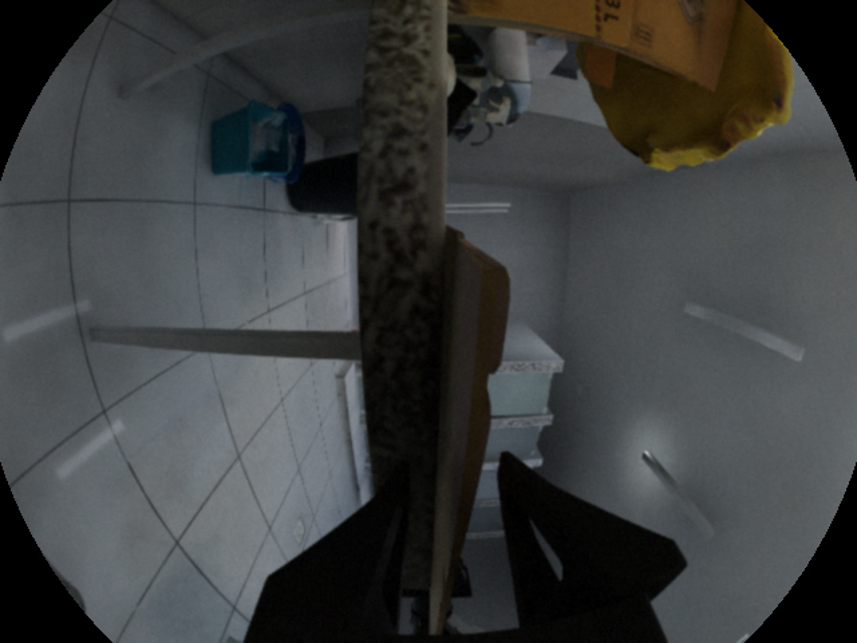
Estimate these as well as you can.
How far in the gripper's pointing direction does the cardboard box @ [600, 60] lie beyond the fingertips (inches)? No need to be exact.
9 inches
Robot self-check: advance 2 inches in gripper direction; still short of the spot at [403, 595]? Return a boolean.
true
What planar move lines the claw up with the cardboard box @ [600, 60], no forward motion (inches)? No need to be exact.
right: 8 inches, up: 12 inches
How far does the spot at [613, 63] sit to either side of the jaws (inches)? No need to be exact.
right: 8 inches
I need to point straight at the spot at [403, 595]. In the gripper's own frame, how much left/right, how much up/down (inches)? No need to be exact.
left: 2 inches, down: 14 inches
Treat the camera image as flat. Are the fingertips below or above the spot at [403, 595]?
above
